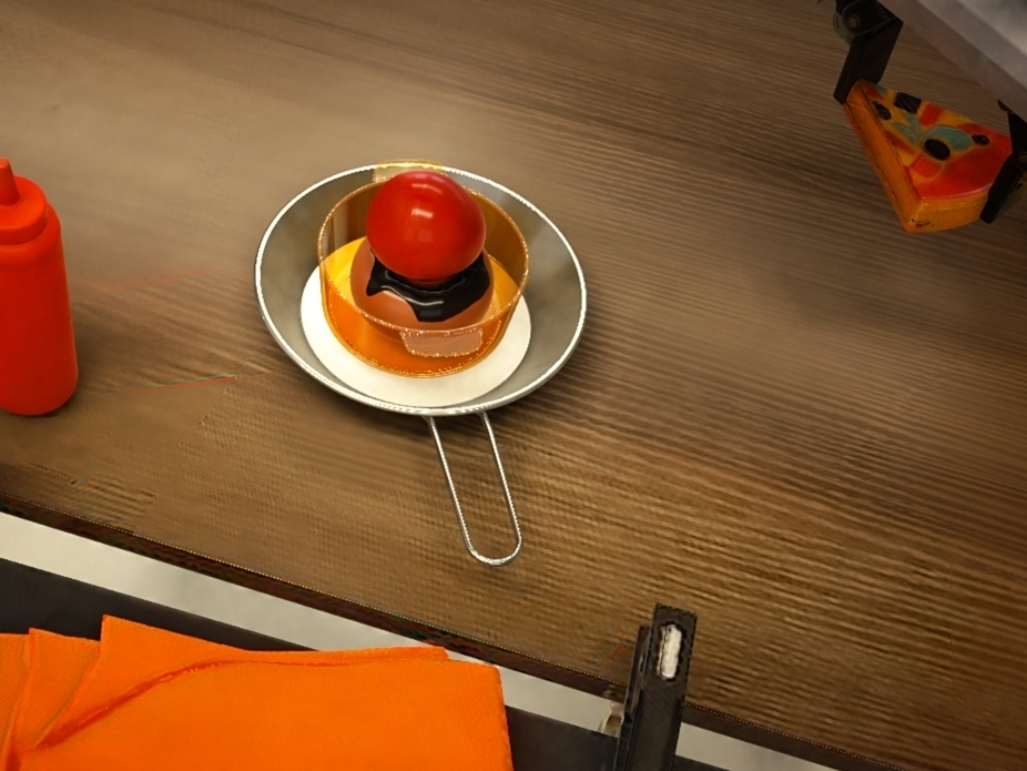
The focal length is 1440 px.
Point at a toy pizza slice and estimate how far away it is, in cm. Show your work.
Pixel: (931, 190)
Endpoints: (859, 140), (988, 196)
Size in the image = √((988 − 859)² + (196 − 140)²) = 141 px
Real size ≈ 5.4 cm
Distance = focal length × real size ÷ size in the image = 1440 × 5.4 ÷ 141 = 55.1 cm
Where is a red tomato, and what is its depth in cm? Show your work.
Pixel: (435, 234)
Endpoints: (365, 224), (485, 224)
Size in the image = 485 − 365 = 120 px
Real size ≈ 4.7 cm
Distance = focal length × real size ÷ size in the image = 1440 × 4.7 ÷ 120 = 56.4 cm
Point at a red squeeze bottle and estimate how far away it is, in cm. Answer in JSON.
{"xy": [41, 331], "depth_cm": 52.0}
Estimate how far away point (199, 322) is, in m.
0.592
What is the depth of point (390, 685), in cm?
47.4
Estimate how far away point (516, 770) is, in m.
0.483
